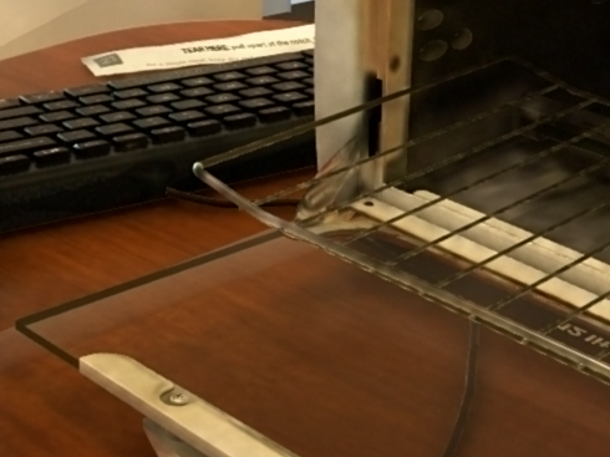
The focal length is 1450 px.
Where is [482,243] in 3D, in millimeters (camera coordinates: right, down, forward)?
(70, 6, 572)

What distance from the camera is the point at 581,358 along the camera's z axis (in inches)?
16.24

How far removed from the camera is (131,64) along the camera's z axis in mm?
825

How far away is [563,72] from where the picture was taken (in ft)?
2.24

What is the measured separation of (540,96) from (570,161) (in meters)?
0.03

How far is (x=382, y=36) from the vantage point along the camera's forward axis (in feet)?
1.89

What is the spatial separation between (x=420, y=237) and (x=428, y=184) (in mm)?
58

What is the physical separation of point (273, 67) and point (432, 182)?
199 mm

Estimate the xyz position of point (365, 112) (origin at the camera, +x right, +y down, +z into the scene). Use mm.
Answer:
(25, -47, 588)

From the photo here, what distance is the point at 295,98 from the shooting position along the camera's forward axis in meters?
0.73

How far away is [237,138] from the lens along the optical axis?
0.68 metres

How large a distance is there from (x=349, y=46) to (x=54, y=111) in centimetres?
20.3

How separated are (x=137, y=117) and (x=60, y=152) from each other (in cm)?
7.1

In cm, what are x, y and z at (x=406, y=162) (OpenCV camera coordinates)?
(4.3, -2.8, 61.0)

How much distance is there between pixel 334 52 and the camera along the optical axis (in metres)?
0.59

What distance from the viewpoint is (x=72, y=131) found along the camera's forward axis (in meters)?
0.69

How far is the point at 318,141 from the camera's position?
611 mm
